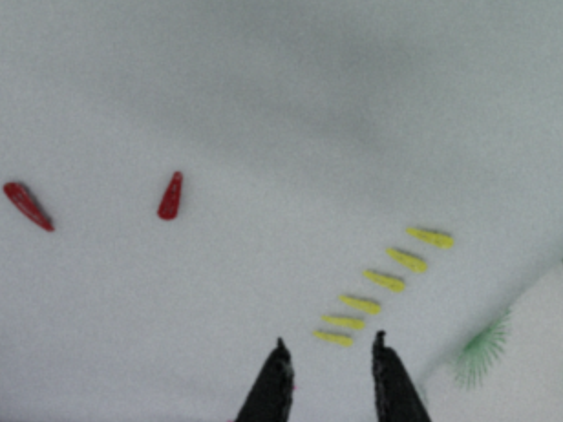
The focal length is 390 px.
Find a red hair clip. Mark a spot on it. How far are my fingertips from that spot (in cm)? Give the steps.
Where the fingertips would meet: pixel (333, 354), depth ≈ 11.3 cm
Red hair clip: pixel (10, 194), depth ≈ 25.2 cm
Ahead = object depth - fingertip depth = 25.2 - 11.3 = 13.9 cm
Right of the fingertips ≈ -20.8 cm
Down from the fingertips ≈ -3.3 cm
Distance = √(ahead² + right² + down²) = √(13.9² + (-20.8)² + (-3.3)²) = 25.2 cm
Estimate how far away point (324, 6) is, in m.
0.215
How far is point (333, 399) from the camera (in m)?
0.465
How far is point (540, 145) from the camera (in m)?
0.288
